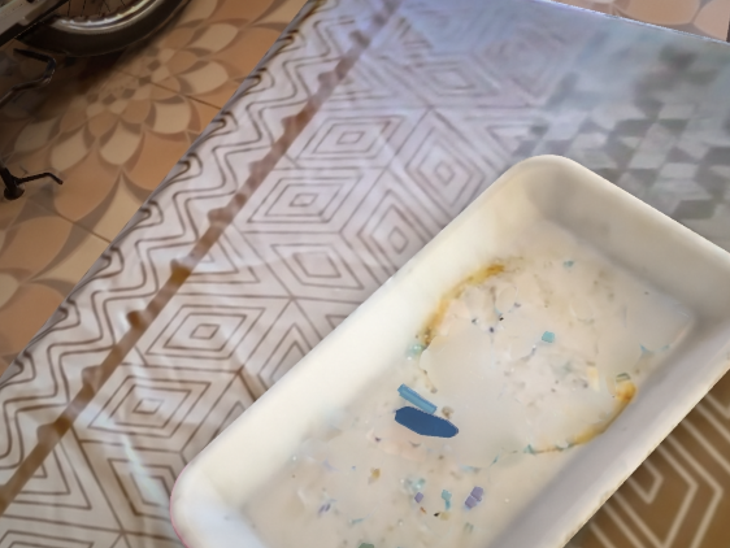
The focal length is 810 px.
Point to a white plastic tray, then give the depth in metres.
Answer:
(537, 343), 0.400 metres

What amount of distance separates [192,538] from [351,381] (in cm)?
10.6

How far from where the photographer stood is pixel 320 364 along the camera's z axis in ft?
1.322

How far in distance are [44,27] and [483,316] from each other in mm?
1583

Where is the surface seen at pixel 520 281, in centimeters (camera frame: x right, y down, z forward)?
(8.1, 0.4, 42.1)

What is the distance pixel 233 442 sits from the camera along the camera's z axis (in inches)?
15.39

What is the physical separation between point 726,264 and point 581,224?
0.077m

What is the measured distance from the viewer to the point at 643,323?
392 mm

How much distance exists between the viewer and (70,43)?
1.770 metres

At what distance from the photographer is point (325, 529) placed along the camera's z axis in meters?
0.378

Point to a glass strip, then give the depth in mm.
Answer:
(409, 413), 390 mm

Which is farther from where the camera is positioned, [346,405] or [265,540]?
[346,405]

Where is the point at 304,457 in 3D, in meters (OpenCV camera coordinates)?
(-0.030, 0.091, 0.399)

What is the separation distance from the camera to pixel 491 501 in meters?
0.366

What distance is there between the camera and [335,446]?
0.399 metres

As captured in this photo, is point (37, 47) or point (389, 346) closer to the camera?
point (389, 346)

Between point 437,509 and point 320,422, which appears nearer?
point 437,509

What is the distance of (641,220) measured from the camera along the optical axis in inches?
15.81

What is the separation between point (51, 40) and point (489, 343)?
160.4 centimetres
